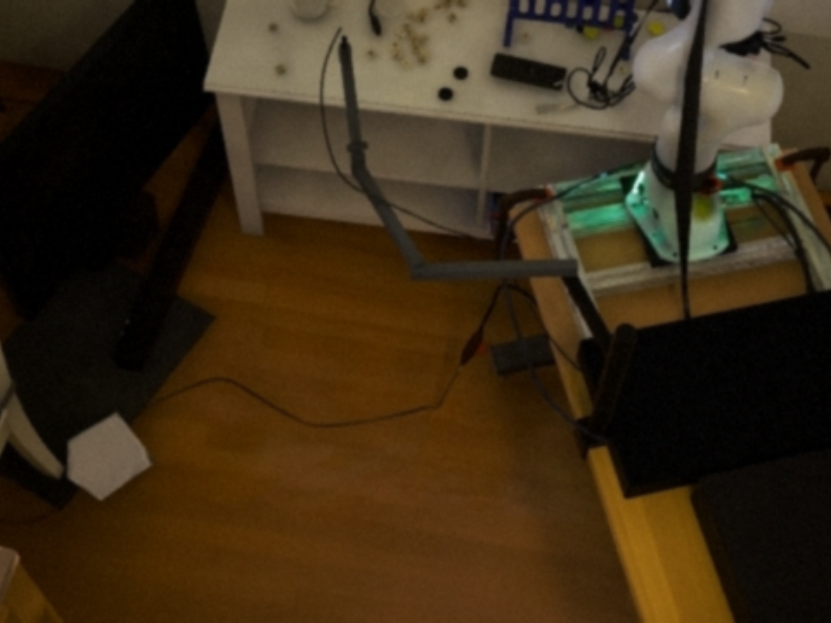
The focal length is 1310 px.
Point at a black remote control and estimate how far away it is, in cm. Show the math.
Pixel: (528, 71)
Edges: (491, 64), (564, 80)
Size in the image = √((564 − 491)² + (80 − 64)²) = 75 px
Actual size ≈ 16.1 cm
Distance = focal length × actual size ÷ size in the image = 1310 × 16.1 ÷ 75 = 281.2 cm
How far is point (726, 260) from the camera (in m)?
2.458
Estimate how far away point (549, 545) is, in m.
2.968
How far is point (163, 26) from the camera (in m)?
3.067
